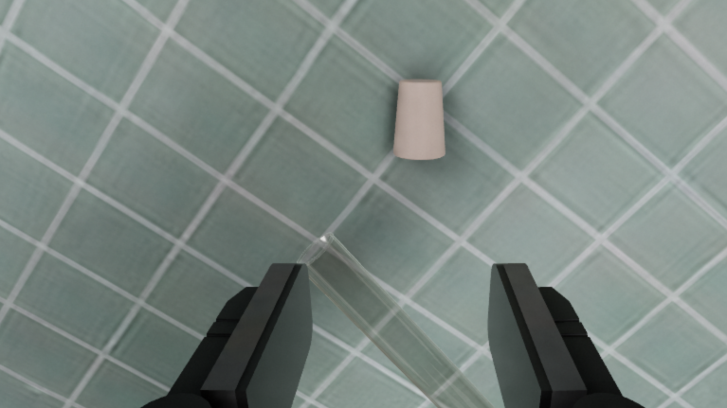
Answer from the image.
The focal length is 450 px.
Which way should the end effector shift to line up with the surface at (55, 176), left or right?
a: left b: right
a
Shift the hand to face the clear test tube @ (461, 393): how much over and up or down?
a: left 25 mm, down 101 mm b: right 25 mm, down 101 mm c: right 25 mm, up 101 mm d: left 25 mm, up 101 mm
b
What planar nudge makes the fingers point straight at the pale pink plug @ (411, 143) (millimetres)?
Right 3 mm, up 16 mm
